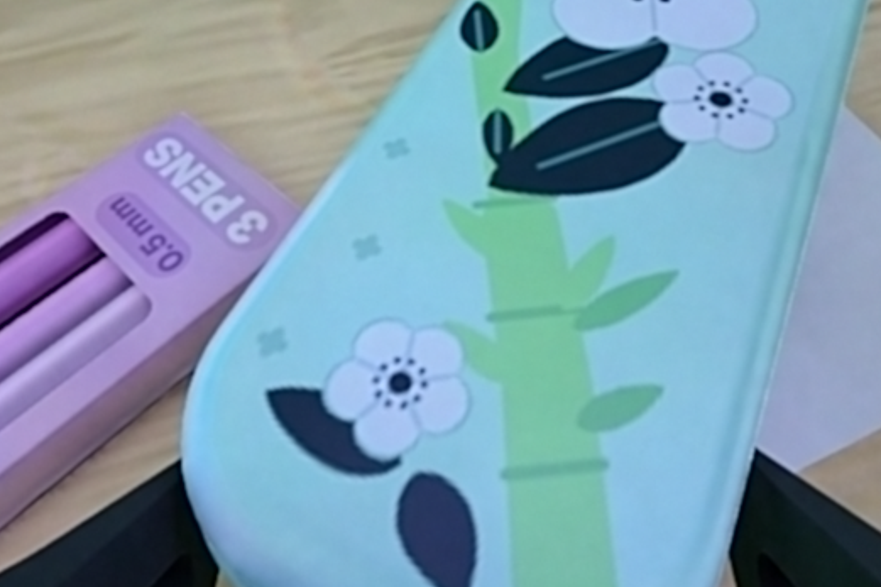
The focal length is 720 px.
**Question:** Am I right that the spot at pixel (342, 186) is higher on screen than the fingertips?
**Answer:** yes

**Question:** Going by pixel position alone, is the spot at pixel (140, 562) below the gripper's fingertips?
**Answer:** yes

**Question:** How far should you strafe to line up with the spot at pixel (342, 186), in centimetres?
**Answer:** left: 2.0

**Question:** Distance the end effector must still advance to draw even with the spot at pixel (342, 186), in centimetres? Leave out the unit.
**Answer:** 1.9

